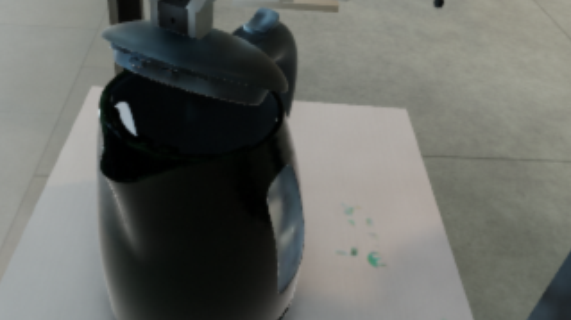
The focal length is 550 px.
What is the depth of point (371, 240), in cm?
53.9
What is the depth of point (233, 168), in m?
0.314
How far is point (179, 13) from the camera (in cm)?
28.9
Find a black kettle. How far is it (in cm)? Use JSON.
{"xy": [203, 177], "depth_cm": 30.9}
